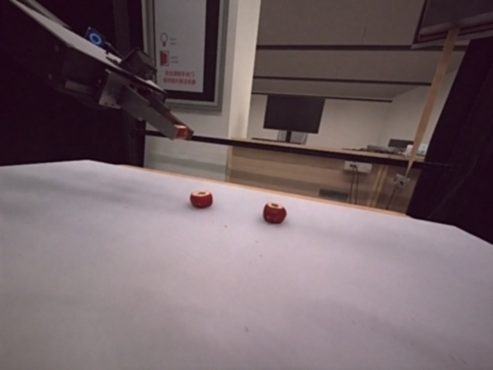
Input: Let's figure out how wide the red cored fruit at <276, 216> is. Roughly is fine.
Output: 3 centimetres.
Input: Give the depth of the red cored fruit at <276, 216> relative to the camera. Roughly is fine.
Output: 20 centimetres.
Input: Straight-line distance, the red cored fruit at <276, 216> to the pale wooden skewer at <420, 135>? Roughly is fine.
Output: 15 centimetres.
